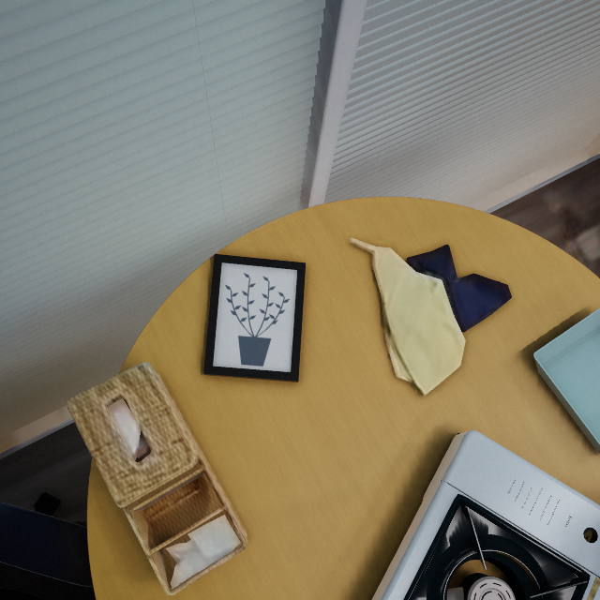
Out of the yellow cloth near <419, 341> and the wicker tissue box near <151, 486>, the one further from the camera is the yellow cloth.
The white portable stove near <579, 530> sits 0.868 m from the camera.
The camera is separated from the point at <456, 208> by 1.102 m.
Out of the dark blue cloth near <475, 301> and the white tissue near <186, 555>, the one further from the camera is the dark blue cloth.
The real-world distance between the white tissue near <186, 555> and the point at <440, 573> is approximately 0.360 m.
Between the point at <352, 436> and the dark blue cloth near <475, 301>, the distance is 0.315 m.
